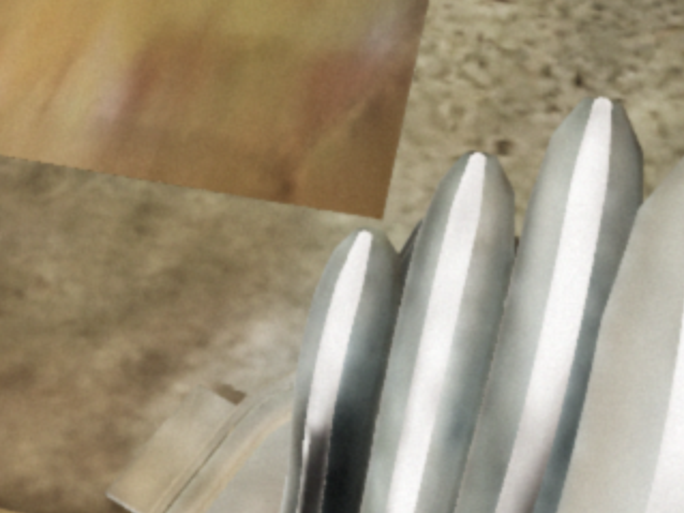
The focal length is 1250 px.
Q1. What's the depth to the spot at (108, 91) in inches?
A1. 69.7

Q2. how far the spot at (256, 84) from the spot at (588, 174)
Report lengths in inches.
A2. 66.9

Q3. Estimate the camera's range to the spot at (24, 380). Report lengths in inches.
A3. 17.6

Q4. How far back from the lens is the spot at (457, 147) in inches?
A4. 21.0

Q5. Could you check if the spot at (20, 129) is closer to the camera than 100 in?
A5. yes

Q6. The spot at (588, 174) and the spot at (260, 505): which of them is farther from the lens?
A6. spot at (260, 505)

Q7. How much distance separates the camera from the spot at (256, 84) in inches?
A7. 70.7

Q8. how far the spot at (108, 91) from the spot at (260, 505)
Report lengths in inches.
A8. 56.1

